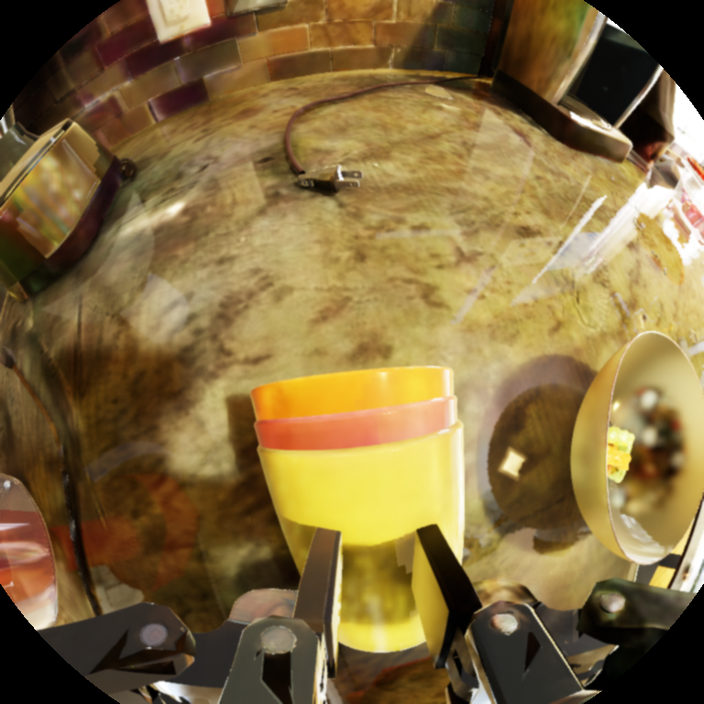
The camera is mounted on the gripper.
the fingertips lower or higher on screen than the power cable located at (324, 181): lower
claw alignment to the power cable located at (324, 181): 0.026 m to the left and 0.192 m up
